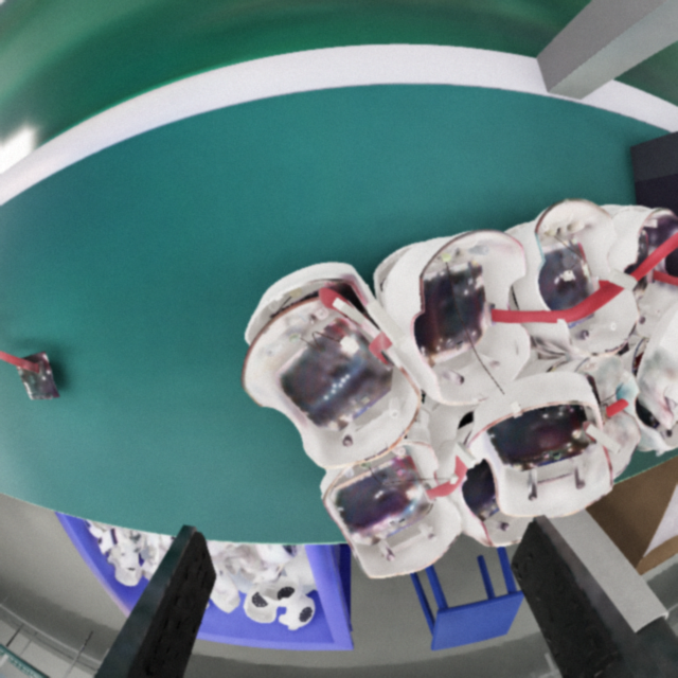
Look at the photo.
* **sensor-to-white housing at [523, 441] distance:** 163 mm
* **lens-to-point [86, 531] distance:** 487 mm
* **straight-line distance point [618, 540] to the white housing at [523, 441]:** 879 mm
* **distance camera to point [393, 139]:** 221 mm
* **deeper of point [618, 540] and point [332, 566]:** point [618, 540]
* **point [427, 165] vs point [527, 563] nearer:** point [527, 563]
